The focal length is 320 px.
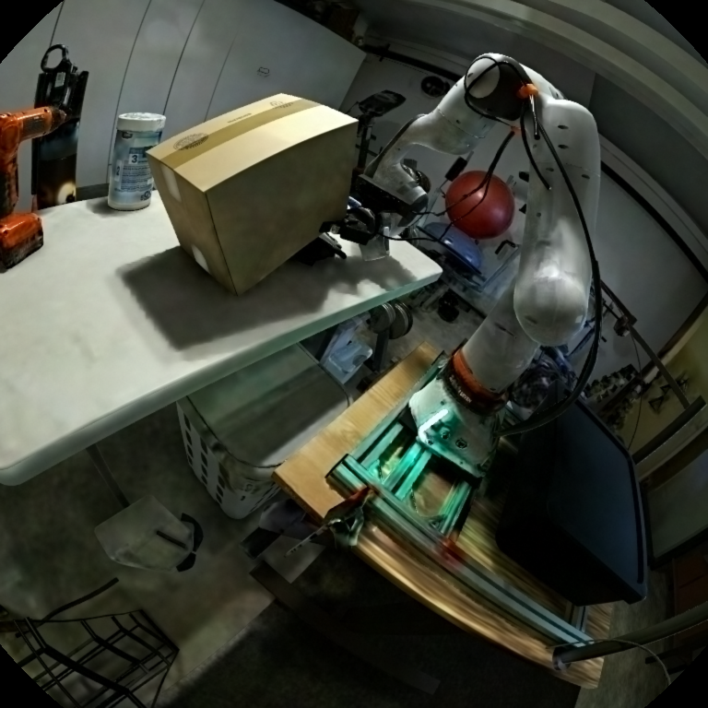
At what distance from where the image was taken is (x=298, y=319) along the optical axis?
50.9 cm

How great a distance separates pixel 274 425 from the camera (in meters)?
0.64

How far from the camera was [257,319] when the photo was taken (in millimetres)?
467

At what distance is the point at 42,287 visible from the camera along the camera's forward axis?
0.30m

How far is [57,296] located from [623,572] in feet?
3.32

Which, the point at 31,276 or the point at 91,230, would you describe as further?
the point at 91,230

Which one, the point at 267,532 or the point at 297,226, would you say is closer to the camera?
the point at 297,226

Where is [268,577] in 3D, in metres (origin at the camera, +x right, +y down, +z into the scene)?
(-0.272, 0.714, 0.807)

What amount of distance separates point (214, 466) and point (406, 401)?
0.52 m

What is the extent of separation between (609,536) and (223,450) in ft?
2.50

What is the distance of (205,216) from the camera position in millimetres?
329

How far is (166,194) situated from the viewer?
1.241 ft

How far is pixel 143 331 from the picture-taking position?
35.4 centimetres

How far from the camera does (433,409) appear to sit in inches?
21.59

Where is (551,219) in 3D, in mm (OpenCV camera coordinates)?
(260, -176, 332)

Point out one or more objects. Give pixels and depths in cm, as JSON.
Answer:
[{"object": "wire rack", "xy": [152, 633], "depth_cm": 49.2}, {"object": "brown box", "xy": [211, 188], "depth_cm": 29.5}, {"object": "black rectangular slab", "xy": [587, 552], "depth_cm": 32.2}, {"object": "laundry hamper", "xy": [253, 483], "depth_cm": 65.2}, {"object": "storage bin", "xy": [344, 361], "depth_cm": 152.7}]

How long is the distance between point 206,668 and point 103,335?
1006 mm

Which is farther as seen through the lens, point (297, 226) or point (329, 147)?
point (297, 226)
